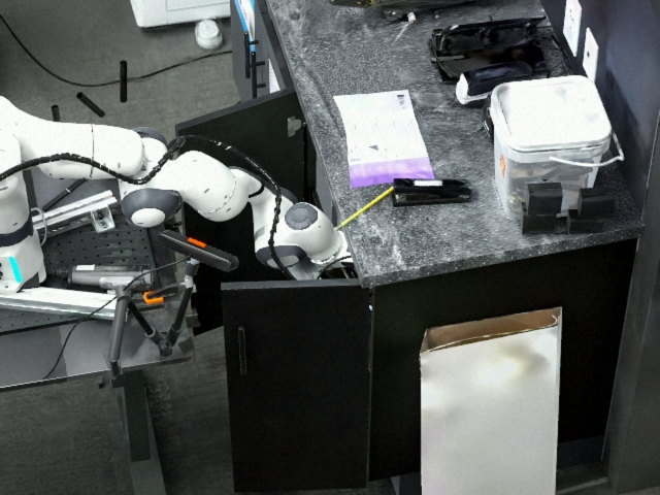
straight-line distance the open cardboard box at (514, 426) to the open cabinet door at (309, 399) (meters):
0.46
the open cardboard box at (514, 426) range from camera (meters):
4.70
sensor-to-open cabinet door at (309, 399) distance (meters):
4.68
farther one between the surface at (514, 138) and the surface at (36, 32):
surface at (36, 32)
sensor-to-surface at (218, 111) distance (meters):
4.74
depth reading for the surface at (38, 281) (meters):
4.41
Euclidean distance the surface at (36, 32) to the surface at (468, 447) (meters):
2.12
